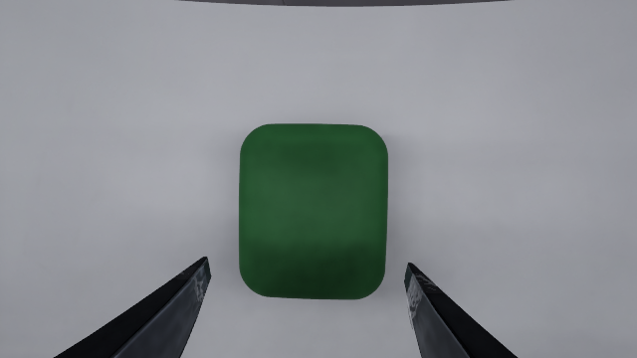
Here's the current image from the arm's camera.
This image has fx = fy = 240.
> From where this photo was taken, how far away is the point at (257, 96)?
185 millimetres
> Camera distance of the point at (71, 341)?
195 millimetres
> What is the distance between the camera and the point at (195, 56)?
185 millimetres
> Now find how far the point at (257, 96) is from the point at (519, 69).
200 millimetres
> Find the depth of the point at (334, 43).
182 millimetres
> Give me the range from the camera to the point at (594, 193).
180 millimetres
